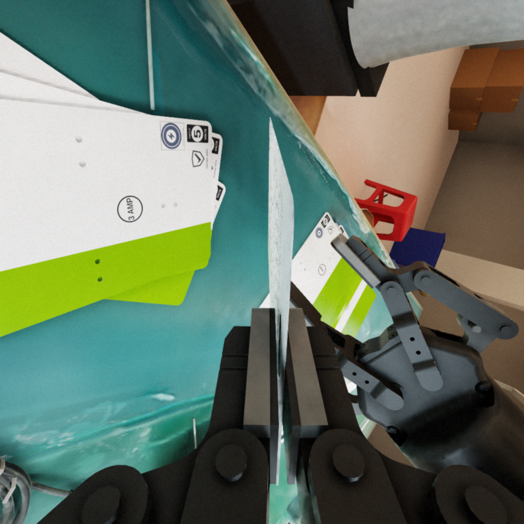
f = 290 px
- How far should the end effector advance along its axis to be level with the coiled dark grey cable seen at 22,477? Report lengths in cm. Round it.
- About 2cm.
- Left or right: which way must the jaws travel to line up with the coiled dark grey cable seen at 22,477?
- Left.
- up or down, end-effector frame, gripper line to the coiled dark grey cable seen at 22,477, how far
Report lengths in cm. Round it.
- Down 12cm.
- Which way, and how far, should the hand shift sideways to be centered on the green white card seen at 339,297? Report lengths in cm. Round it.
- Right 11cm.
